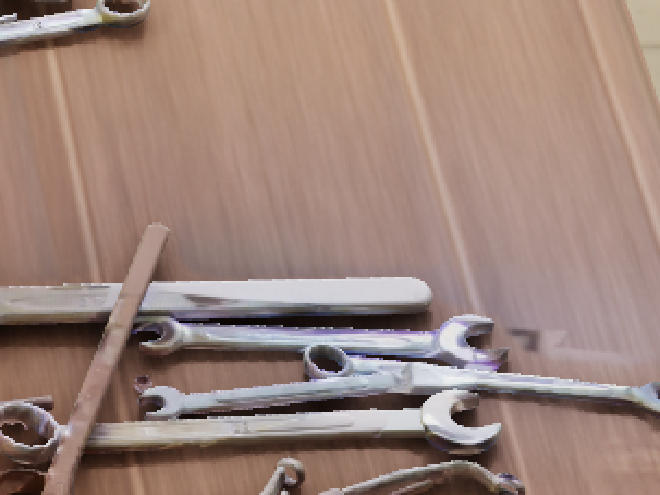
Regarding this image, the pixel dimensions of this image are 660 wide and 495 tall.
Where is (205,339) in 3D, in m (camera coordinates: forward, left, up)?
(1.776, 0.048, -0.035)

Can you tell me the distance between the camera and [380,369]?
5.824 feet

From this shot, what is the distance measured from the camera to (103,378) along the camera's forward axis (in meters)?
1.739

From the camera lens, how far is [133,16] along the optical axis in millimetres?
1913

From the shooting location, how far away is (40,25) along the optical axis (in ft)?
6.247

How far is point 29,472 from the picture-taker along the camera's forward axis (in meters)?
1.702

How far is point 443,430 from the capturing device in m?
1.749

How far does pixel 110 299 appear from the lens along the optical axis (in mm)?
1780

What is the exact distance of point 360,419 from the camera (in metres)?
1.752

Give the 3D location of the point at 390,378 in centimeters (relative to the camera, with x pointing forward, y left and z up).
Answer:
(176.7, -2.3, -5.0)

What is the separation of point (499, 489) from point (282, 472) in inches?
3.32

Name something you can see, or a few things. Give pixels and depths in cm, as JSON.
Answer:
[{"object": "heavy spanner", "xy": [90, 304], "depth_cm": 177.7}]
